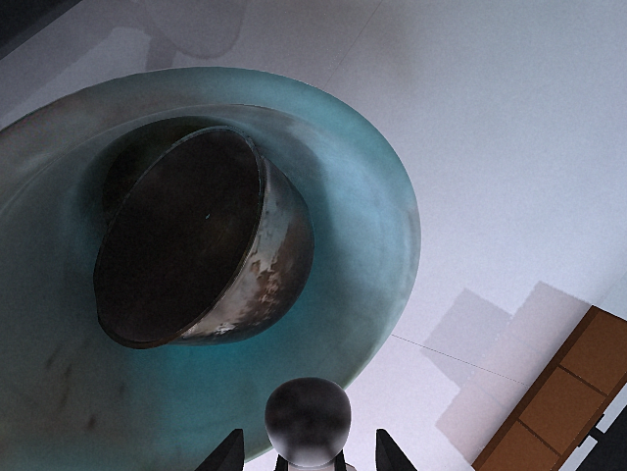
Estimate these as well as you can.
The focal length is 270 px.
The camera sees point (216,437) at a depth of 10.8 in.
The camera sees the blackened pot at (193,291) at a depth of 17.2 in.
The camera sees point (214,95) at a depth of 5.6 in.
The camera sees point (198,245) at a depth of 18.3 in.
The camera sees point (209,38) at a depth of 14.8 in.
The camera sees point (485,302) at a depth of 48.4 in.
